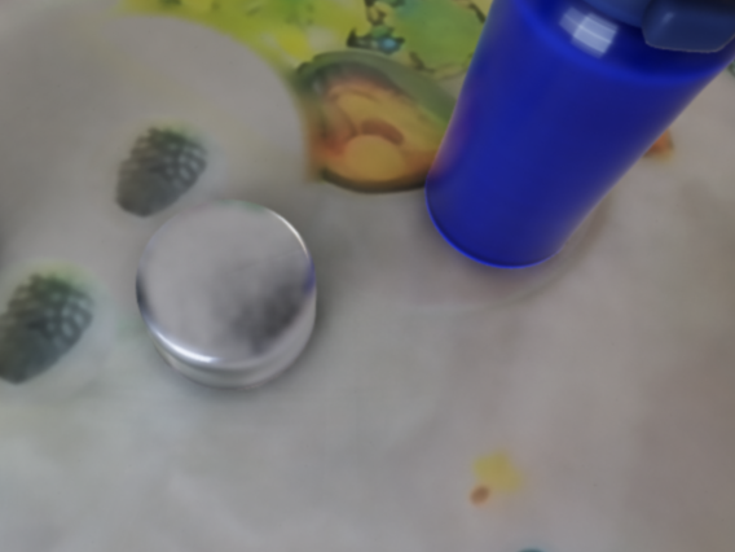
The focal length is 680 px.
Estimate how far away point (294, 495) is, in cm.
25.8
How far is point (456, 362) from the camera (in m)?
0.28
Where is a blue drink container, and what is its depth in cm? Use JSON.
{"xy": [628, 49], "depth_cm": 17.6}
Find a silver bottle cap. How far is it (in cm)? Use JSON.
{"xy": [221, 264], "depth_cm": 25.5}
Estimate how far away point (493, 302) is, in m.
0.29
